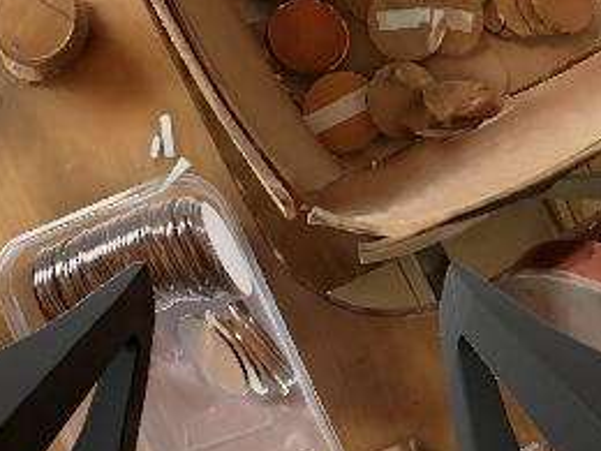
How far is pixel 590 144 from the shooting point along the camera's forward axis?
7.06 inches

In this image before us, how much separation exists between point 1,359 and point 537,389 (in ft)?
0.230

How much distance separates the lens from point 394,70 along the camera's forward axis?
346 millimetres

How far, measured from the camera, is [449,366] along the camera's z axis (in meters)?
0.111

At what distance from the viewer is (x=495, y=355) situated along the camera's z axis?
0.087 metres

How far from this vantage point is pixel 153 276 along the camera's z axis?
257mm

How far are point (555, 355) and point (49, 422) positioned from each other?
0.066 meters

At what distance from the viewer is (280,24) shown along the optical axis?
1.124ft

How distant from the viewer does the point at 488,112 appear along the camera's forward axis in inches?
12.52

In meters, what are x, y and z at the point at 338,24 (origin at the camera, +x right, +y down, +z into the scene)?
(0.024, -0.123, 0.343)

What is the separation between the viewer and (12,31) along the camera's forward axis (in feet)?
0.894

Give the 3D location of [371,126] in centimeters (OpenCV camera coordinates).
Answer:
(4.3, -6.0, 34.9)

